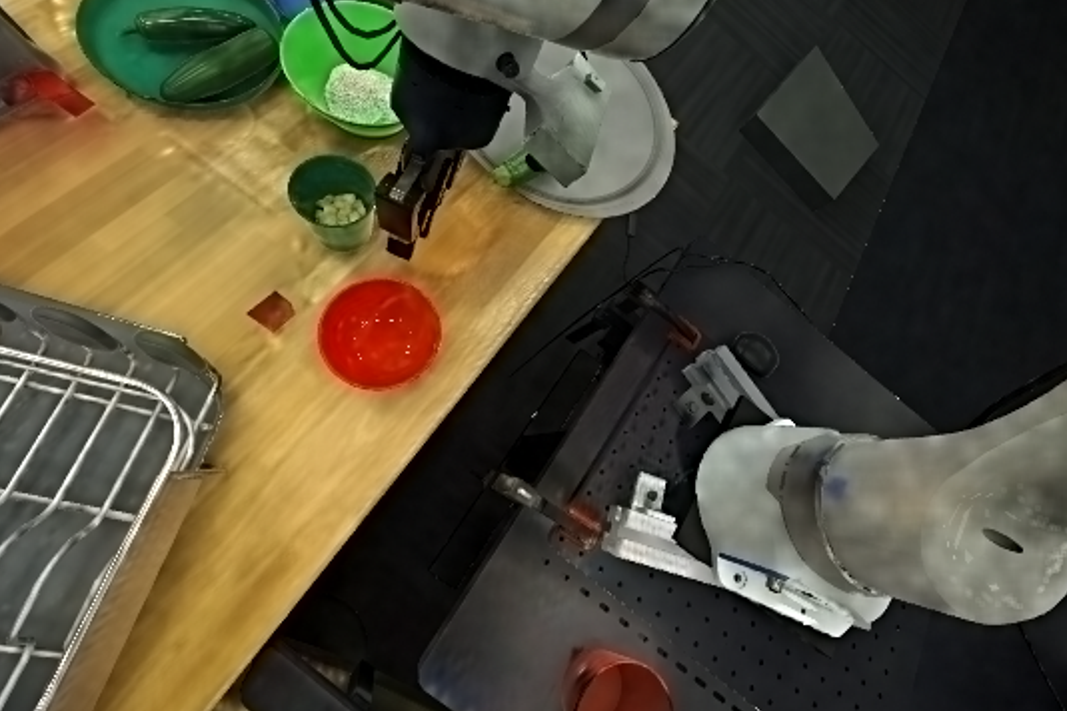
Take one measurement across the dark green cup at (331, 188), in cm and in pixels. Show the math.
True size ≈ 9.4 cm
Edge pixels: (331, 153), (331, 249)
Size in pixels = 249 − 153 = 96 px
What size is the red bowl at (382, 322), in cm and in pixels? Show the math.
True size ≈ 11.0 cm
Edge pixels: (379, 277), (379, 391)
Size in pixels = 391 − 277 = 114 px
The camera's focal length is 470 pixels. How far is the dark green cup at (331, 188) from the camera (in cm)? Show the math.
Distance = focal length × true size / size in pixels = 470 × 9.4 / 96 = 46.0 cm
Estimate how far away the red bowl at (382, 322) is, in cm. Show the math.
Distance = focal length × true size / size in pixels = 470 × 11.0 / 114 = 45.4 cm
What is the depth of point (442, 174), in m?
0.342
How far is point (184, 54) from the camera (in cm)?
50.8
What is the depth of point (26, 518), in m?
0.351
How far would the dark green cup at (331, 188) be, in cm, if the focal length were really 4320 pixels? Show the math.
Distance = focal length × true size / size in pixels = 4320 × 9.4 / 96 = 423.0 cm
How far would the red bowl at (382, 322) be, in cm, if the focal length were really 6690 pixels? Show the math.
Distance = focal length × true size / size in pixels = 6690 × 11.0 / 114 = 645.5 cm
